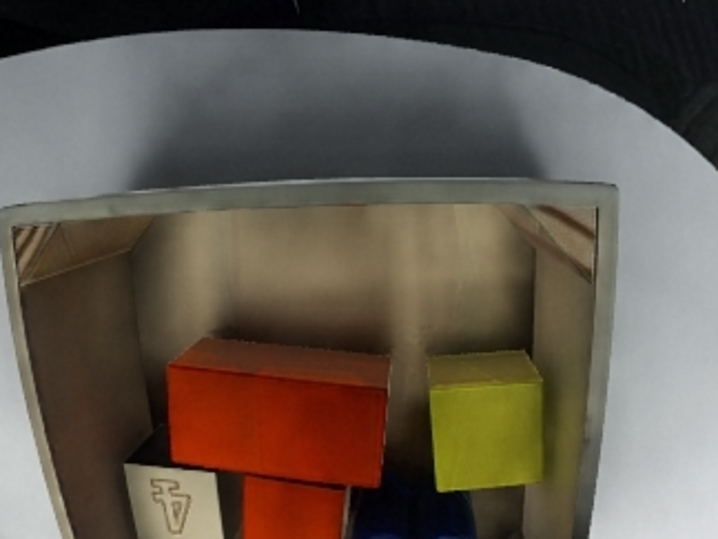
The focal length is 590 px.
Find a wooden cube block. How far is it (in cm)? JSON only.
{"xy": [193, 522], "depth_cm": 15.6}
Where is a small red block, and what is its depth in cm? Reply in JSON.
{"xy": [289, 513], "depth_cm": 15.6}
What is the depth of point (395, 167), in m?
0.163
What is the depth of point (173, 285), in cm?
16.8
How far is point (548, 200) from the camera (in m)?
0.106
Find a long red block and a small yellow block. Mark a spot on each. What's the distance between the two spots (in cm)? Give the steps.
Long red block: at (220, 398), depth: about 14.7 cm
Small yellow block: at (495, 387), depth: about 14.5 cm
Offset across the image: about 7.0 cm
Depth offset = 14.7 - 14.5 = 0.2 cm
Straight-line distance = sqrt(offset across the image^2 + depth offset^2) = sqrt(7.0^2 + 0.2^2) = 7.0 cm
